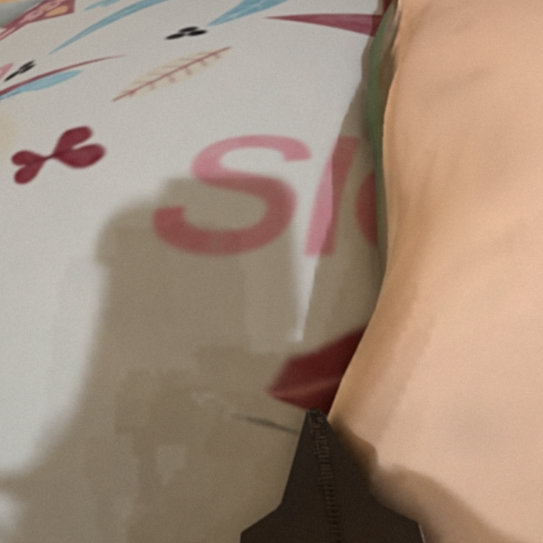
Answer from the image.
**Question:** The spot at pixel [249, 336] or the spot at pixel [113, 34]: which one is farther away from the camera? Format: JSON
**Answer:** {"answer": "spot at pixel [113, 34]"}

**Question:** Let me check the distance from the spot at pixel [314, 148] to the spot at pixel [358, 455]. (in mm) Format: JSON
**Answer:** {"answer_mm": 131}

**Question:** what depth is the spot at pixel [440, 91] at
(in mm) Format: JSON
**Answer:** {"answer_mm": 77}

